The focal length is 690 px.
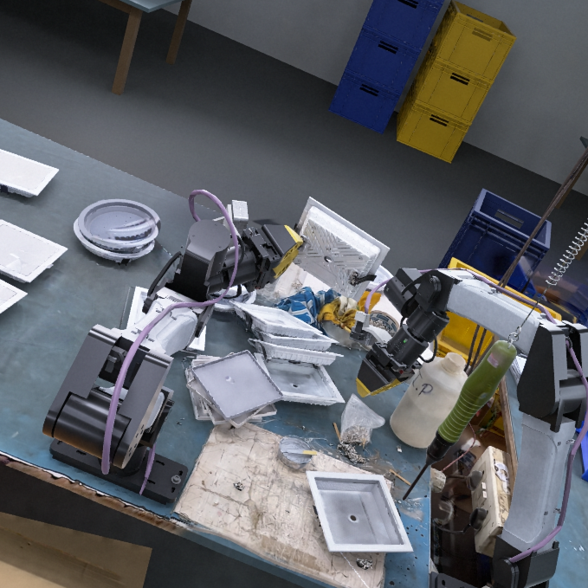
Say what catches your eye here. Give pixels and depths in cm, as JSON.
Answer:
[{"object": "white square light housing", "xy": [351, 495], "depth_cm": 113.8}]

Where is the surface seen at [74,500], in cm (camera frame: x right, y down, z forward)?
(-48.3, 45.4, 152.6)

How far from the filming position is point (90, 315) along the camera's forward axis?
51.12 inches

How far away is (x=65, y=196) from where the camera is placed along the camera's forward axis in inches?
63.17

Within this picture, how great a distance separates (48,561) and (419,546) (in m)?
0.600

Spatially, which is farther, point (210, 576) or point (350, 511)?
point (210, 576)

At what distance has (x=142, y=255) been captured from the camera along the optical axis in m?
1.463

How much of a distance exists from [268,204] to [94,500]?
7.189ft

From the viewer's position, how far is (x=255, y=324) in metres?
1.363

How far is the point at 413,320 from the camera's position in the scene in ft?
3.803

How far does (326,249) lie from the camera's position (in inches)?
42.19

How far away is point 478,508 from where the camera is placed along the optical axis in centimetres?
135.9

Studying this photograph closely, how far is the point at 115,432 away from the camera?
2.315ft

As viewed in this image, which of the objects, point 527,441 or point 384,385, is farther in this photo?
point 384,385

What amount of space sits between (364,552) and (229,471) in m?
0.243

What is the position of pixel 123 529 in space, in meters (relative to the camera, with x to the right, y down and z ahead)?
(-0.372, 0.514, 1.511)

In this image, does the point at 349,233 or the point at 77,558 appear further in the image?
the point at 77,558

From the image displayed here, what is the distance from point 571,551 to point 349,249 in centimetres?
72.5
